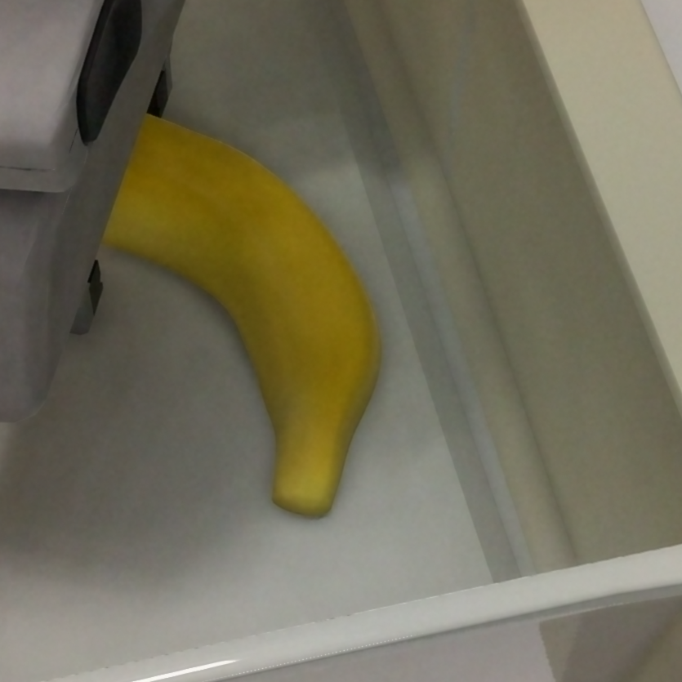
depth at the yellow banana near (289, 266): 0.391 metres.
farther from lens, the spot at (433, 56) or the spot at (275, 648): The spot at (433, 56).
viewer distance to the spot at (255, 10): 0.469 metres.
the spot at (380, 651) depth: 0.228 metres.
the spot at (508, 484) camera range: 0.399 metres.
estimated 3D distance, the spot at (2, 414) to the yellow banana near (289, 266): 0.102 metres.
the spot at (46, 141) z distance from camera: 0.255 metres.
depth at the spot at (2, 414): 0.318 metres.
